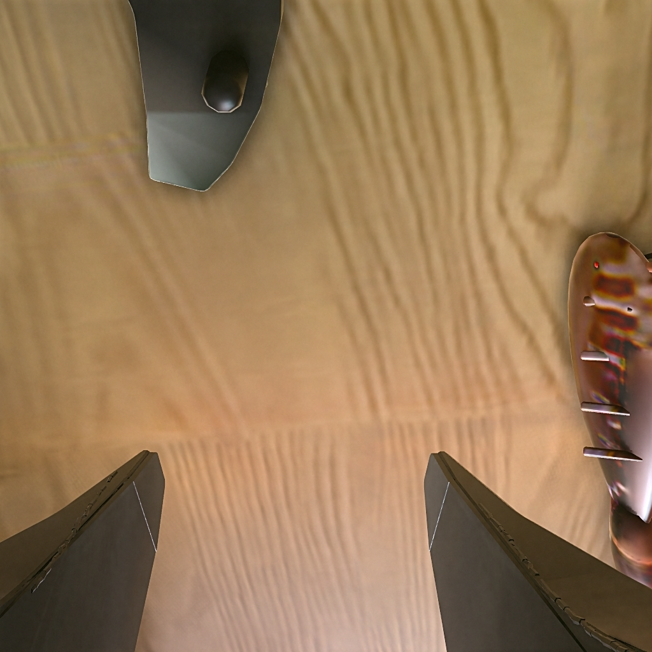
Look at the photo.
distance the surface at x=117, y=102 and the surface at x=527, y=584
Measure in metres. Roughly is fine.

0.17 metres

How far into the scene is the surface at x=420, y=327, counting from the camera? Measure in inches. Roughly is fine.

10 inches

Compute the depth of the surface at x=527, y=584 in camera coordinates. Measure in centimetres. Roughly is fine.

9 centimetres

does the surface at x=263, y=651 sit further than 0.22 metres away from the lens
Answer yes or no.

yes

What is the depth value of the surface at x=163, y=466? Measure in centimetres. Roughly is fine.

28 centimetres

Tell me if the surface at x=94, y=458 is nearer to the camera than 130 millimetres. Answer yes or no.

no

